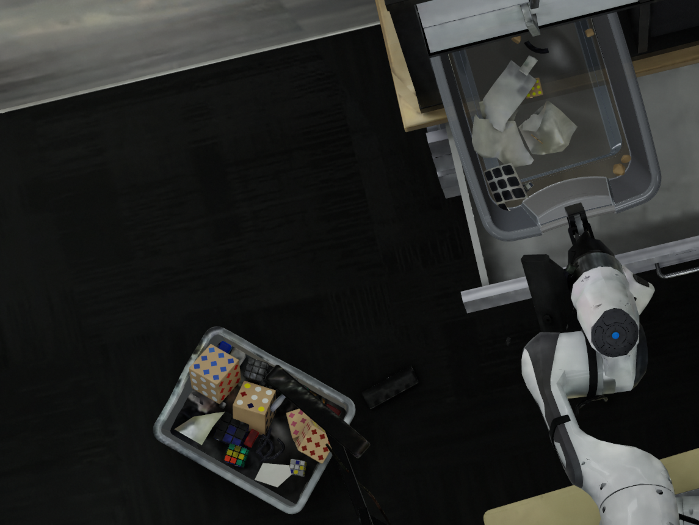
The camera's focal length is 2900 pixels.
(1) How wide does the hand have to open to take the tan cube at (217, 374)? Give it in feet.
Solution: 0.3 ft
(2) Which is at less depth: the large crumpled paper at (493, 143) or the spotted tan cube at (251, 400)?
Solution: The large crumpled paper
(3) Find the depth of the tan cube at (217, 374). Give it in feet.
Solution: 18.0 ft
